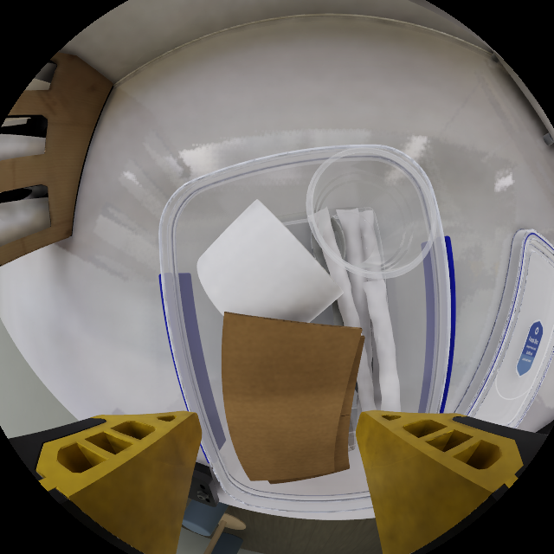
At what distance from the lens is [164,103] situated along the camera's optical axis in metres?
0.167

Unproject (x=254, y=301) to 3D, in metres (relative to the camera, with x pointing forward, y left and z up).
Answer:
(0.082, 0.009, -0.009)

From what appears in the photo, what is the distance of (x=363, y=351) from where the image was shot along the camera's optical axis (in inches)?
4.55

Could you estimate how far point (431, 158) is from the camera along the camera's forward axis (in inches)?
4.70

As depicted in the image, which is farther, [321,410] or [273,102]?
[273,102]

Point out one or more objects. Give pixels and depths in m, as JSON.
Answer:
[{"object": "clear plastic cup", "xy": [383, 205], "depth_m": 0.094}, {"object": "brown cup sleeve", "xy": [281, 383], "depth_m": 0.086}, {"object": "white wrapped straw", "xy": [384, 358], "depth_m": 0.098}]

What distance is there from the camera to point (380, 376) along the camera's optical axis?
0.320 ft

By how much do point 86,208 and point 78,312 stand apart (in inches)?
5.50

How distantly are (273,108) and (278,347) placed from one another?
17.9 cm

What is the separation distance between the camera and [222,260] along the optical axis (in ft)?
0.282

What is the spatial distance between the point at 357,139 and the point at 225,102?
0.125 meters

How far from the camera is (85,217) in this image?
196 mm

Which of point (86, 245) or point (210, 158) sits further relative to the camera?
point (86, 245)

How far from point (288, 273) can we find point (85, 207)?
0.977 feet

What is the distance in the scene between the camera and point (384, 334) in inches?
4.07

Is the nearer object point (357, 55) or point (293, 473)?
point (293, 473)

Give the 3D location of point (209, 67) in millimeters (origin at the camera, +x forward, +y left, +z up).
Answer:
(156, 78, 240)

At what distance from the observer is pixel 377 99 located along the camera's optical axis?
0.409 ft
